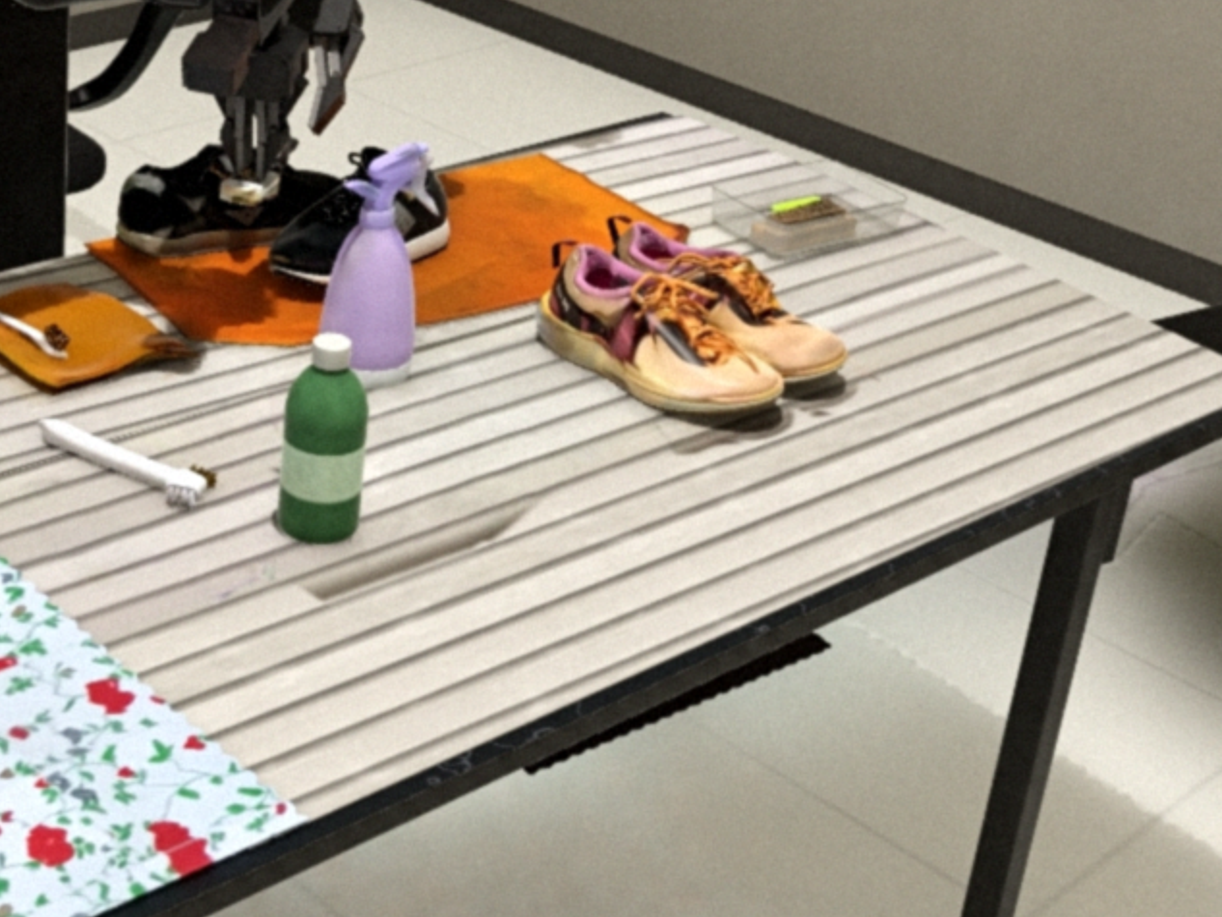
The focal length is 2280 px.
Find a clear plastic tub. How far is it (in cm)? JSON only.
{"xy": [728, 199], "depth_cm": 232.4}
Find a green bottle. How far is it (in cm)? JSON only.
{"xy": [313, 466], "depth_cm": 171.5}
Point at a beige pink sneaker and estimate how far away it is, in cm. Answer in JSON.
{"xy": [705, 365], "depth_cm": 195.6}
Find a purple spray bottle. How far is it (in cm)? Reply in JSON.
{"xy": [373, 269], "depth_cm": 194.6}
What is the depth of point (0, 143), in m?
2.412
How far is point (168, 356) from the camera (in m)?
1.985
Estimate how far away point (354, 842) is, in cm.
146.2
